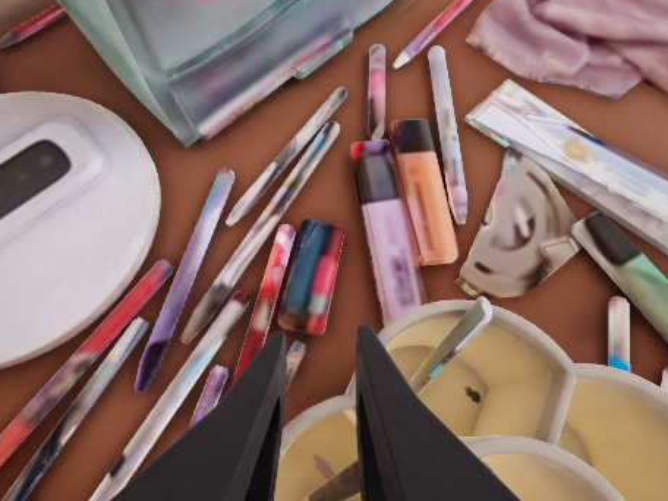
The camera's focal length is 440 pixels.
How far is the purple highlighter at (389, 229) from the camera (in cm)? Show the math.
Real span ~ 2.4 cm
Endpoints: (366, 235), (408, 226)
Span in pixels = sqrt((408 - 366)**2 + (235 - 226)**2) = 43 px
Depth = focal length * real span / span in pixels = 440 * 2.4 / 43 = 24.6 cm
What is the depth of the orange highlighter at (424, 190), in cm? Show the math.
Real span ~ 2.5 cm
Endpoints: (403, 196), (443, 186)
Span in pixels = sqrt((443 - 403)**2 + (196 - 186)**2) = 41 px
Depth = focal length * real span / span in pixels = 440 * 2.5 / 41 = 26.8 cm
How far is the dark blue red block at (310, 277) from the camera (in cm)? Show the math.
Real span ~ 6.3 cm
Endpoints: (299, 332), (322, 221)
Span in pixels = sqrt((322 - 299)**2 + (332 - 221)**2) = 113 px
Depth = focal length * real span / span in pixels = 440 * 6.3 / 113 = 24.5 cm
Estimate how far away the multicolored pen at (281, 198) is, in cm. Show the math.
Real span ~ 15.9 cm
Endpoints: (183, 342), (335, 121)
Span in pixels = sqrt((335 - 183)**2 + (342 - 121)**2) = 268 px
Depth = focal length * real span / span in pixels = 440 * 15.9 / 268 = 26.1 cm
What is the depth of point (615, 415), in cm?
17.6
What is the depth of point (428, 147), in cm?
27.2
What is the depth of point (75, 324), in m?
0.22
